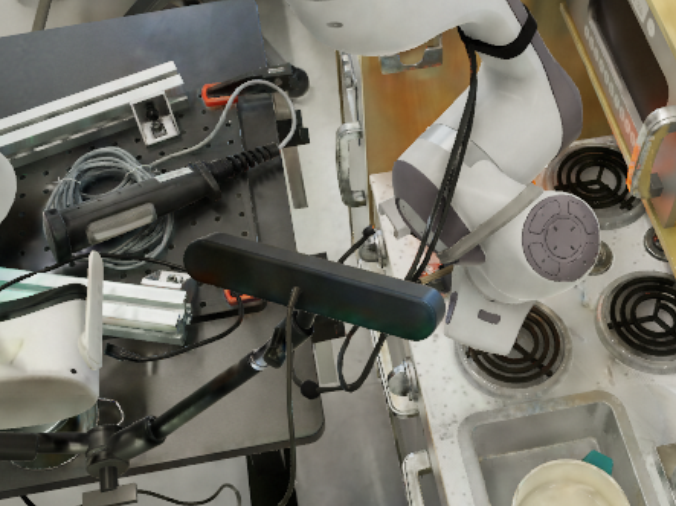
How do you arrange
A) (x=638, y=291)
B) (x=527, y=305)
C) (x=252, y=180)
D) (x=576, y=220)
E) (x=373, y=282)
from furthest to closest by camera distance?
(x=638, y=291) > (x=252, y=180) > (x=527, y=305) > (x=576, y=220) > (x=373, y=282)

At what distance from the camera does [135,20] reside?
4.103 feet

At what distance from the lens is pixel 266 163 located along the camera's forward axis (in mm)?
1112

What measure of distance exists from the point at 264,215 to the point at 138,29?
12.98 inches

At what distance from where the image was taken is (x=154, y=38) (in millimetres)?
1231

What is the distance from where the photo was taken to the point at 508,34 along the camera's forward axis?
2.552 ft

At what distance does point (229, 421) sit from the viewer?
3.094 feet

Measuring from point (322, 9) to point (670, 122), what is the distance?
0.349 metres

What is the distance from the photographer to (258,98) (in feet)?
3.827

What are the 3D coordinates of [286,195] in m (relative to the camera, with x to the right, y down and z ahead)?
(-0.055, -0.061, 1.085)

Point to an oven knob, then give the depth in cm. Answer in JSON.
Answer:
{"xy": [399, 381], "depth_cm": 119.4}

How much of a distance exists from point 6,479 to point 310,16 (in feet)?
1.710

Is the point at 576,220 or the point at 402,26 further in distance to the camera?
the point at 576,220

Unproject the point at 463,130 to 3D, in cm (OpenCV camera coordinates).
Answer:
(10.0, -9.8, 81.6)

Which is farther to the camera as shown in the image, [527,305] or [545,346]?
[545,346]

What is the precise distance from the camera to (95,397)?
2.796ft

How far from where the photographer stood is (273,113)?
1.152 m

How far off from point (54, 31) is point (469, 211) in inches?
26.21
